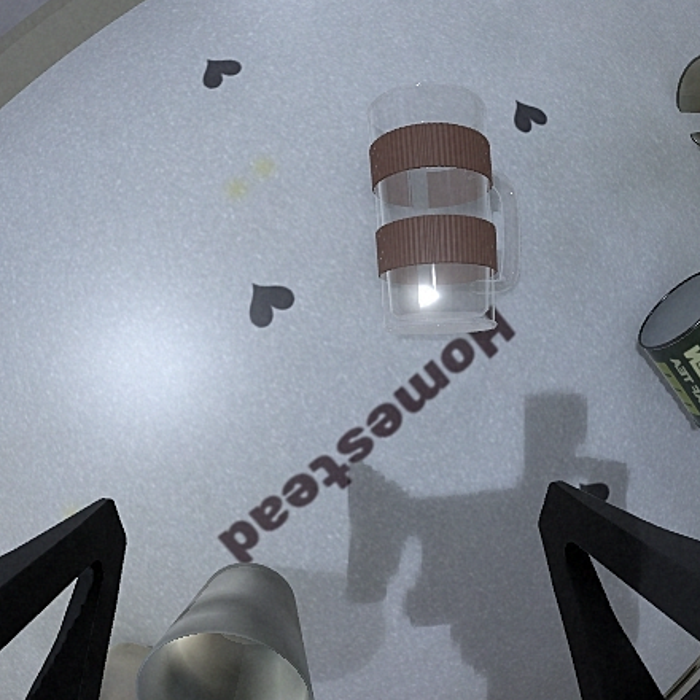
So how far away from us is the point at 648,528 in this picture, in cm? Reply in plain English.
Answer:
Its depth is about 7.6 cm.
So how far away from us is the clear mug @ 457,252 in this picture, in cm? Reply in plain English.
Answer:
Its depth is about 23.8 cm.
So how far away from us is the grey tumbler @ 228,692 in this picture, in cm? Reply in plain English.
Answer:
Its depth is about 21.7 cm.
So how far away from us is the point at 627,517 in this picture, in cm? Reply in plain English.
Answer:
Its depth is about 8.2 cm.
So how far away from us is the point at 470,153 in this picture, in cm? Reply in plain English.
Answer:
Its depth is about 24.2 cm.
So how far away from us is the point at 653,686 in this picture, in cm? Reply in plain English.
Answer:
Its depth is about 7.5 cm.
